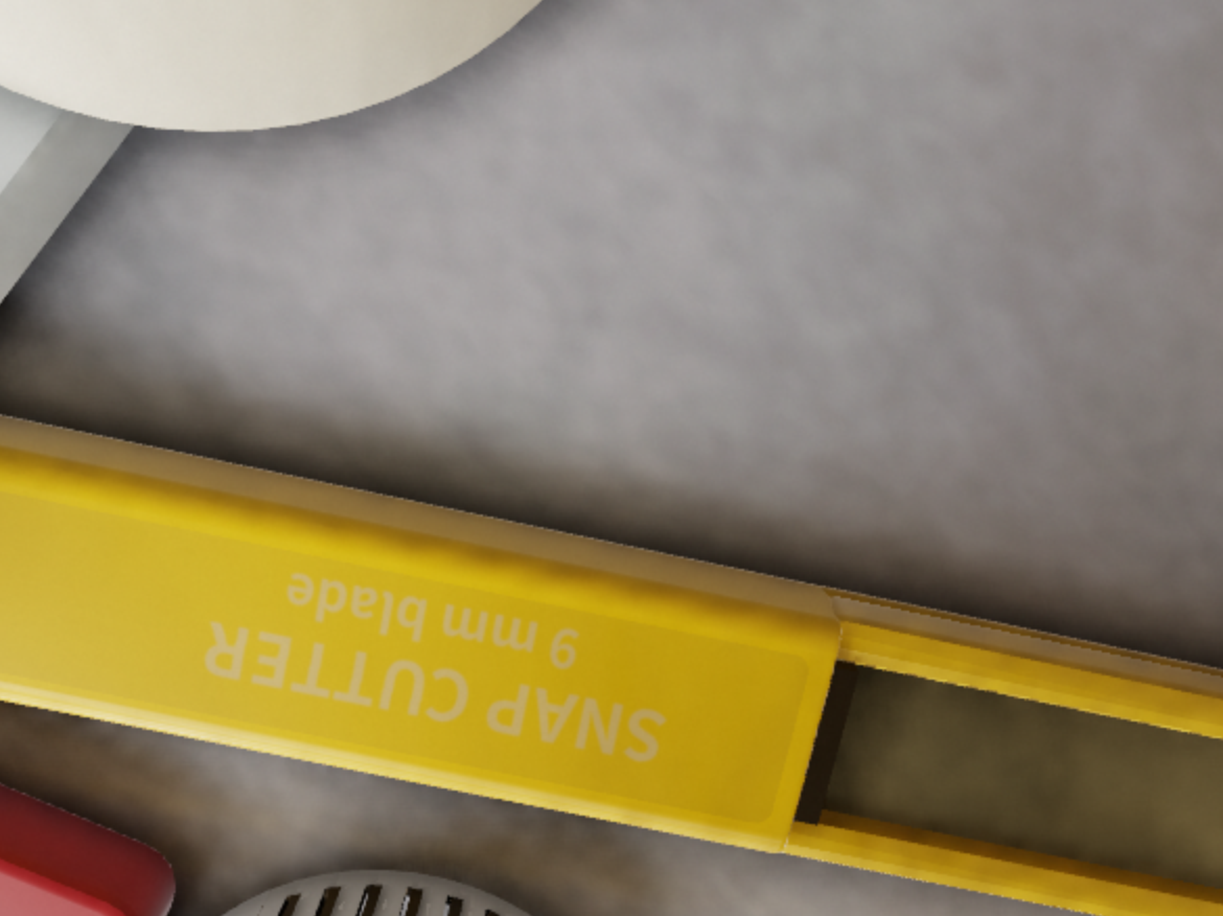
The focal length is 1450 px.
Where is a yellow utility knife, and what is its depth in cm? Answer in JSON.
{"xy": [506, 647], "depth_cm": 8.5}
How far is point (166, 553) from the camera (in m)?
0.084
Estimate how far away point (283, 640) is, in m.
0.085
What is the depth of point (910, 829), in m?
0.091
